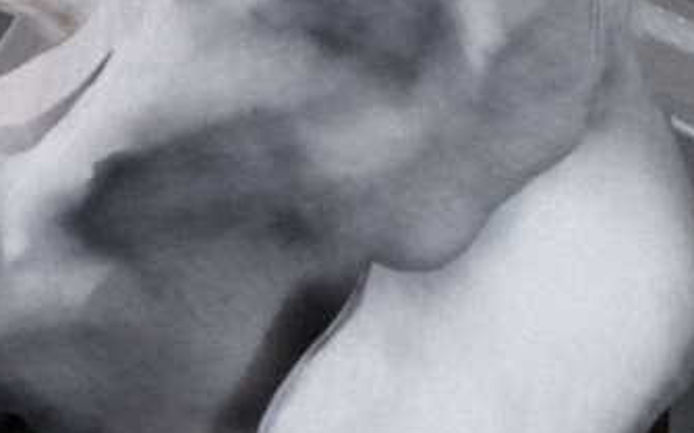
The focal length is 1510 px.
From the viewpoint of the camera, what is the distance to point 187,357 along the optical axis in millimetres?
80

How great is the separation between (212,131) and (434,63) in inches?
0.49

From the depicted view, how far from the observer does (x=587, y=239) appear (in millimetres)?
78

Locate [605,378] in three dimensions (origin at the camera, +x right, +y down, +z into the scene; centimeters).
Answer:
(1.3, 0.8, 7.6)

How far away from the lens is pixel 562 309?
0.078 meters

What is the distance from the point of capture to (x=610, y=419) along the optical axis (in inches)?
2.98

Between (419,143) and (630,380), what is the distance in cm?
1.6

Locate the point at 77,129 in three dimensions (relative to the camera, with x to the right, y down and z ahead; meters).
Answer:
(-0.013, -0.004, 0.074)

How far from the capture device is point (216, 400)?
0.271ft

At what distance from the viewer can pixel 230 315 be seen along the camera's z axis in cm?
8.1

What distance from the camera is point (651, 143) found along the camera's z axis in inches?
3.18

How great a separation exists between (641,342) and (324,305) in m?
0.019

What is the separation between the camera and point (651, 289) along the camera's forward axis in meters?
0.077

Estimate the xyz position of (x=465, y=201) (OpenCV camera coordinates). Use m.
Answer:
(0.006, -0.001, 0.079)

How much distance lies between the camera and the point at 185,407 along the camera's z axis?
8.2cm

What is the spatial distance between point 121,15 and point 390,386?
2.4 centimetres
